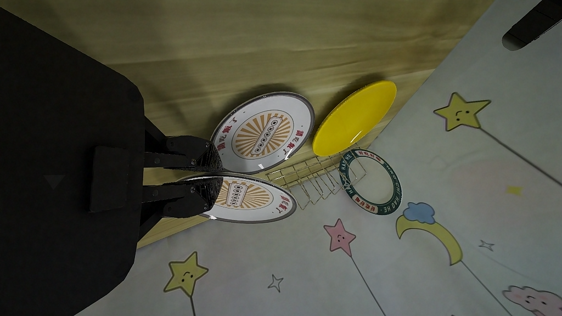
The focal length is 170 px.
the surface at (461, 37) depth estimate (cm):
32.8
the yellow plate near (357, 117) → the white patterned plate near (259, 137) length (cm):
23.3
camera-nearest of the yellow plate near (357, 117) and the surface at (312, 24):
surface at (312, 24)
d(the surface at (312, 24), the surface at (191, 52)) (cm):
12.6
